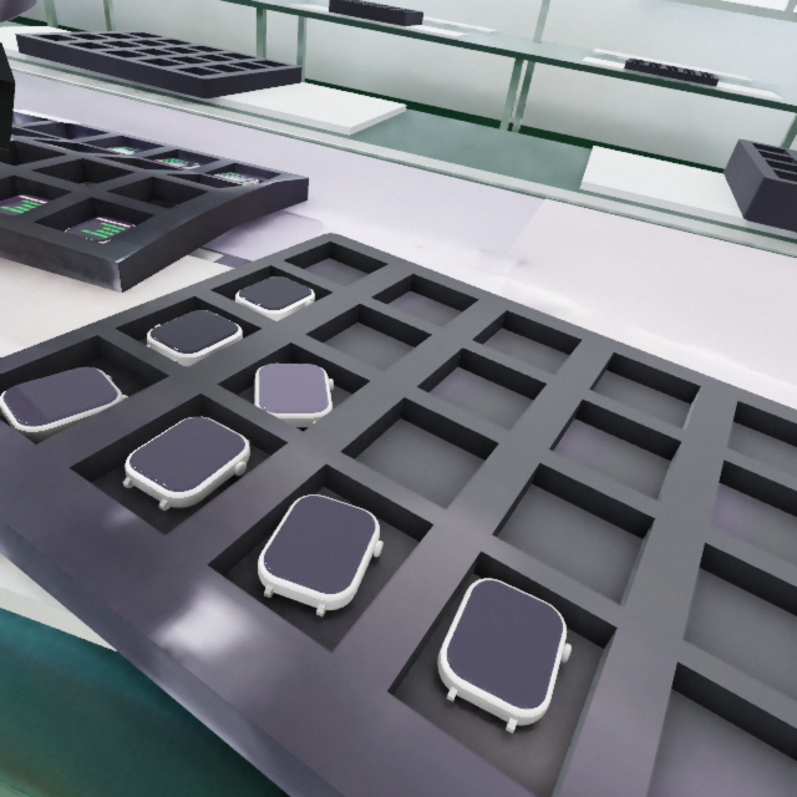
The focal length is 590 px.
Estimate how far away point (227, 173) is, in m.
0.612
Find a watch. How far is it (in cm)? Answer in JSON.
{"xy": [504, 675], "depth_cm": 18.4}
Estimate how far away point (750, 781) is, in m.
0.181
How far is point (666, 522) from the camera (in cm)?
24.8
